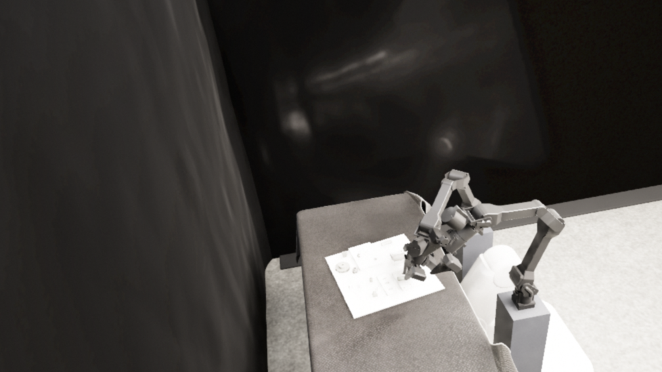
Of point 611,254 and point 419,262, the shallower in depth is point 419,262.
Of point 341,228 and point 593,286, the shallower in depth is point 341,228.
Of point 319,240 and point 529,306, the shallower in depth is point 529,306.
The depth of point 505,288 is 2.1 meters.
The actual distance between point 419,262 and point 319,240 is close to 0.6 meters.
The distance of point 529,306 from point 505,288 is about 0.3 meters.
